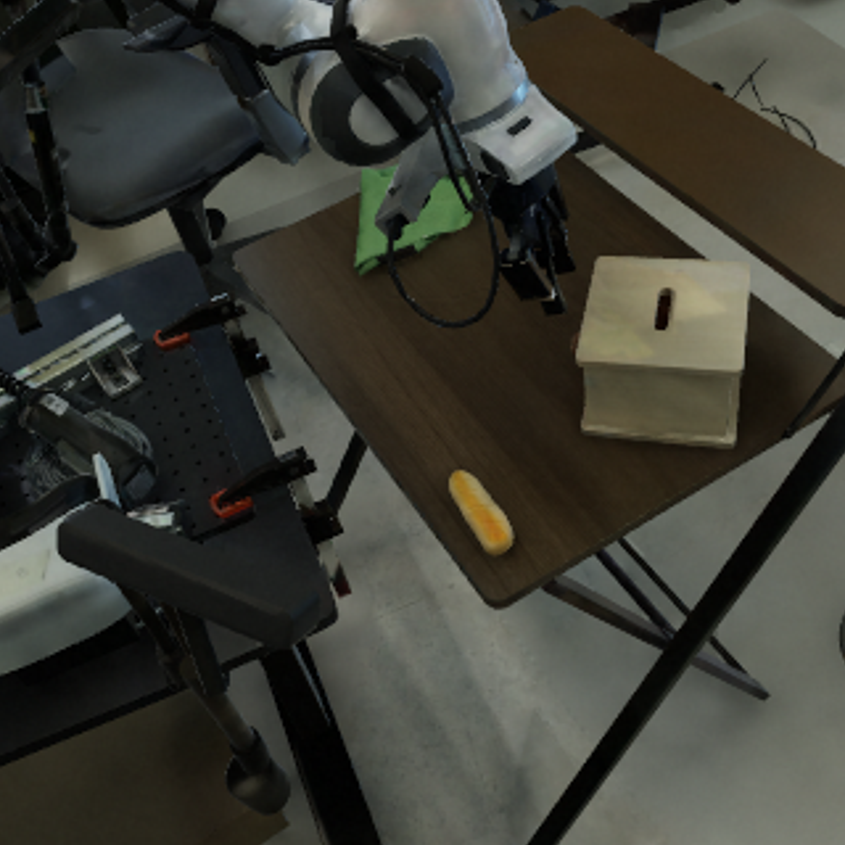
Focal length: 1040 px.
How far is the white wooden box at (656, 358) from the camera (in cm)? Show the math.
Real size ≈ 18.2 cm
Edge pixels: (650, 440), (664, 258)
Size in the image = √((664 − 650)² + (440 − 258)²) = 183 px
Distance = focal length × real size ÷ size in the image = 1040 × 18.2 ÷ 183 = 103.4 cm
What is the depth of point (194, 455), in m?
1.081
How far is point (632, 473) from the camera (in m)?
1.010
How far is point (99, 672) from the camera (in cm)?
94.3
